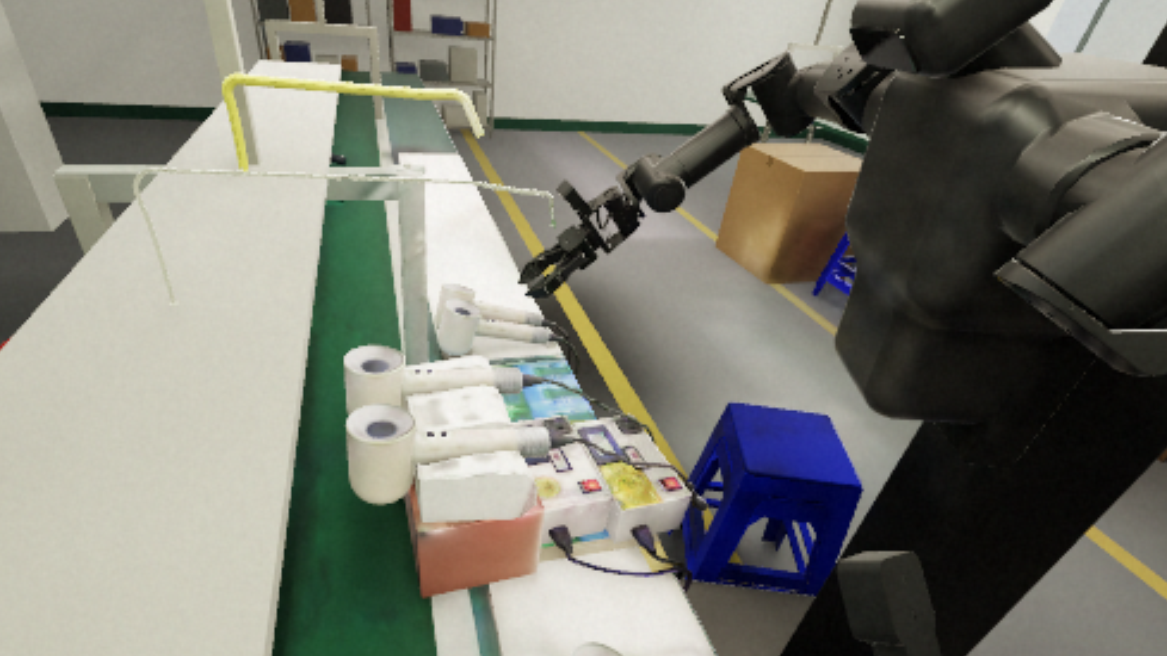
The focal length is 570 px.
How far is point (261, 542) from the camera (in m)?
0.32
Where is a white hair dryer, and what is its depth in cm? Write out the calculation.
Location: (383, 473)
Endpoints: (348, 453), (548, 453)
Apparent size = 548 - 348 = 200 px
Physical size ≈ 24.1 cm
Depth = focal length × physical size / apparent size = 570 × 24.1 / 200 = 68.7 cm
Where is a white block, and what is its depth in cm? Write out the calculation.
Location: (449, 485)
Endpoints: (415, 488), (536, 484)
Apparent size = √((536 - 415)² + (488 - 484)²) = 121 px
Physical size ≈ 14.6 cm
Depth = focal length × physical size / apparent size = 570 × 14.6 / 121 = 68.8 cm
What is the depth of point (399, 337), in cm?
129.5
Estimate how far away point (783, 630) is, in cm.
134.3
